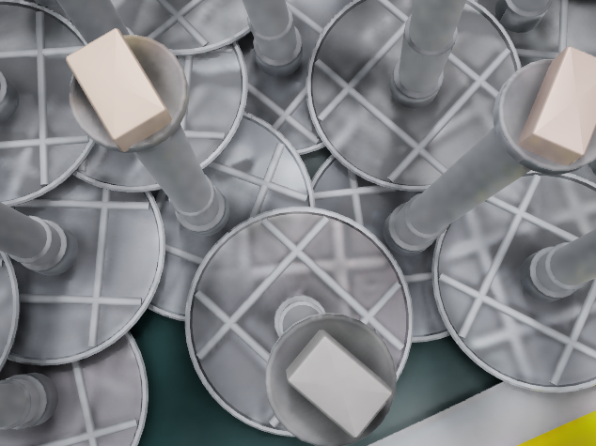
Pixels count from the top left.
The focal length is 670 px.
Tell me whether point x=150, y=5 is closer to the camera than point x=21, y=401. (yes/no)
no

depth from camera for the gray stand at x=256, y=314
A rough figure will do. Reply in plain English.
The picture puts the gray stand at x=256, y=314 at a depth of 11 in.

How far is point x=186, y=304 from where the picture was taken? A rough figure will do. Reply in plain English.
From the viewpoint of this photo, point x=186, y=304 is 11 in away.

The long yellow tape strip at x=592, y=438 — depth? A rough figure will do. Reply in plain English.
The long yellow tape strip at x=592, y=438 appears at a camera distance of 11 in.

Check: point x=187, y=58 nearer than 20 in to camera? (yes/no)
yes

how far apart the long yellow tape strip at x=592, y=438 and the gray stand at x=256, y=314
A rough figure will do. Reply in plain English.
A string stretched from the long yellow tape strip at x=592, y=438 to the gray stand at x=256, y=314 would measure 6 in.

Is point x=152, y=90 less than 3.4 in away from where the picture was taken? (yes/no)
no

